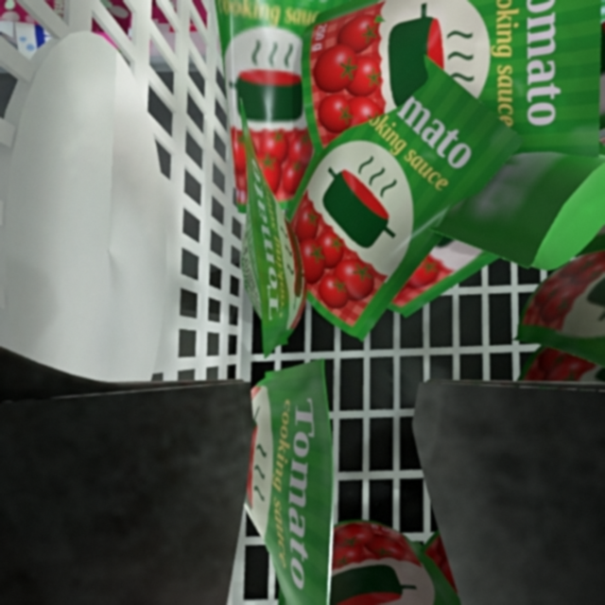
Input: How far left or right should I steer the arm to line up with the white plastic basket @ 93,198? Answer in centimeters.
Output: left 7.5
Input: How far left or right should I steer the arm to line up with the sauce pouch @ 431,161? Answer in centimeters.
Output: right 6.5
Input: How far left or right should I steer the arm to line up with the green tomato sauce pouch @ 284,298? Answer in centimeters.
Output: left 1.5
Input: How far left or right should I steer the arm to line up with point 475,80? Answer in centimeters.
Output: right 8.7
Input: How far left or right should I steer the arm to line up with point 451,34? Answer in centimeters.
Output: right 7.4
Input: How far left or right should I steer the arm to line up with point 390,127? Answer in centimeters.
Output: right 4.5
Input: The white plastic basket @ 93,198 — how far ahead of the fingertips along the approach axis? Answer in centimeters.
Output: 9.1
